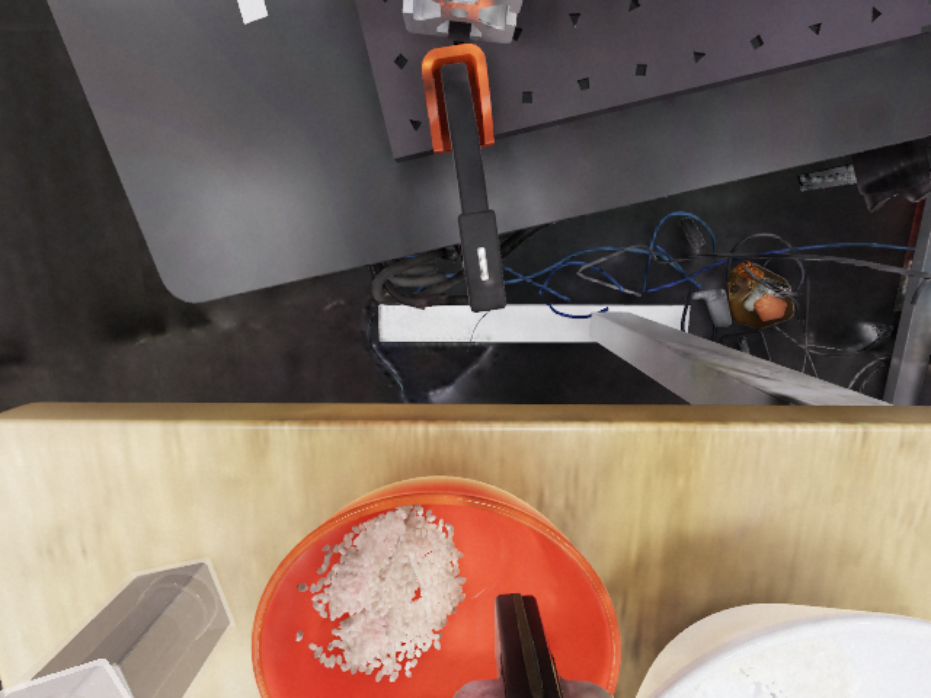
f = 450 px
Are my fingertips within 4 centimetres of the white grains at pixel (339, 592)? no
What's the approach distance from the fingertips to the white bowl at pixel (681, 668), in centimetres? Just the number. 1.3
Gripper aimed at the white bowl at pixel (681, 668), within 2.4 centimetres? no
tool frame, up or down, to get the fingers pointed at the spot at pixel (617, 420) up
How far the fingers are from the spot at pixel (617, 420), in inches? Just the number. 3.3
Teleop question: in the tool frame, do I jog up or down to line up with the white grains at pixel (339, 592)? down
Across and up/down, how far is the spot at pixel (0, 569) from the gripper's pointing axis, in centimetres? left 21.1, down 2.0
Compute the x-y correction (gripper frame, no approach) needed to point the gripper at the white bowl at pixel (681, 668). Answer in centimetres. right 5.5, down 2.5
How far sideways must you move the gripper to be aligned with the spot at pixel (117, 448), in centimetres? left 15.3
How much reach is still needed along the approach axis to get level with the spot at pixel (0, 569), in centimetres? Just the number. 5.7
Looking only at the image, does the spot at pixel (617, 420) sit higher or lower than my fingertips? higher
